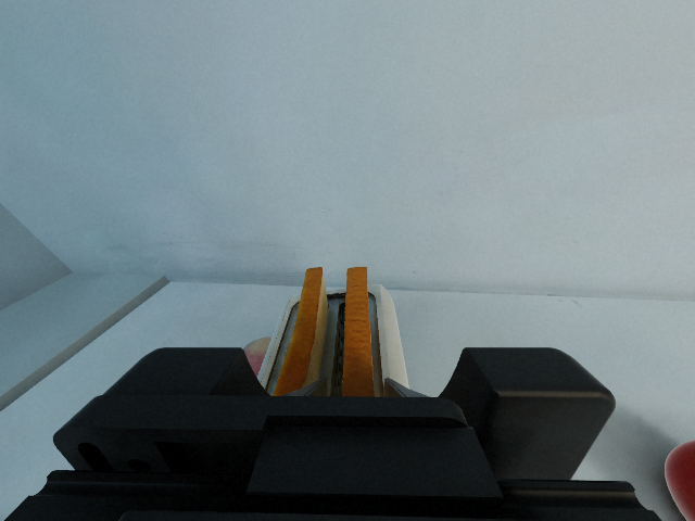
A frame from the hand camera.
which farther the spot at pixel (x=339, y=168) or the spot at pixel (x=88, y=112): the spot at pixel (x=88, y=112)
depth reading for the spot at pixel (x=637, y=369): 289 millimeters
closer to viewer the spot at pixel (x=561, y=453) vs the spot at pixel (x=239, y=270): the spot at pixel (x=561, y=453)
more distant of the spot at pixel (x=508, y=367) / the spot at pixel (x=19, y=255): the spot at pixel (x=19, y=255)
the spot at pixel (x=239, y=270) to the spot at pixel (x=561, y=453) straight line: 660 millimeters
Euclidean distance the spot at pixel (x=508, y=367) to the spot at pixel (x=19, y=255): 1370 millimeters
